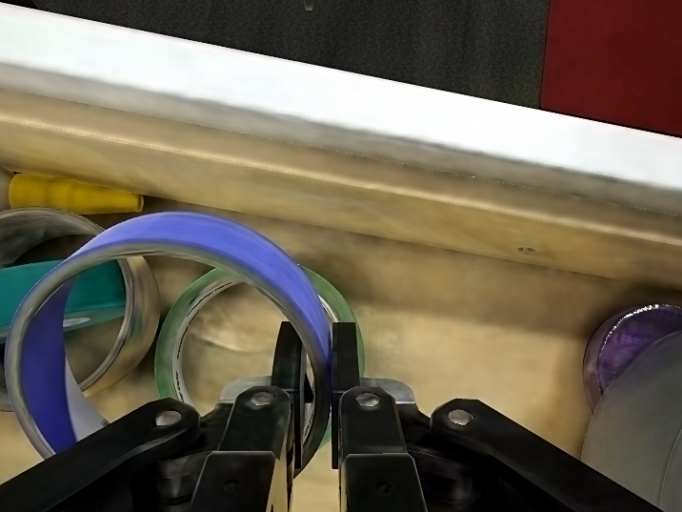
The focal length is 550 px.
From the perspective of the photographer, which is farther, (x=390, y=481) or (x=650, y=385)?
(x=650, y=385)

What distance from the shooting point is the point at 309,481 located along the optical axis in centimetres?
25.9

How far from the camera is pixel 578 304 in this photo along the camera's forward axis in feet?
0.939

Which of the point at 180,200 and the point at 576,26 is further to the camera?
the point at 576,26

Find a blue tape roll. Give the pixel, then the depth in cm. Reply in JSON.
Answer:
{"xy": [36, 367], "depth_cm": 14.7}

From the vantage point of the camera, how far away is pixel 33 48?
0.168 metres

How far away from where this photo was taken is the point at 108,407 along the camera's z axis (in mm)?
253

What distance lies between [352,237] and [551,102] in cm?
96.0

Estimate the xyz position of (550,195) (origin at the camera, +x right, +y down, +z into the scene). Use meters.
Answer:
(0.078, -0.022, 0.206)

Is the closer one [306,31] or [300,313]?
[300,313]

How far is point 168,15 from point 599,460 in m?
1.062

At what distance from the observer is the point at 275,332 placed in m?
0.267

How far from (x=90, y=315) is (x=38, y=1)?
41.40 inches

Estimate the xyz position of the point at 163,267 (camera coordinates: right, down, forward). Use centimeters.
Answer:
(-8.6, 0.6, 26.5)

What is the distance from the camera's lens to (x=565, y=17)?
112.3 cm

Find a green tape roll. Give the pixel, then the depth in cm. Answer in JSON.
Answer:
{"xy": [172, 352], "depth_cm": 23.6}

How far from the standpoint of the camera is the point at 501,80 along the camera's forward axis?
1.097 metres

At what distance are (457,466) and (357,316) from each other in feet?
0.546

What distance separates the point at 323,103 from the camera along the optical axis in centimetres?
17.6
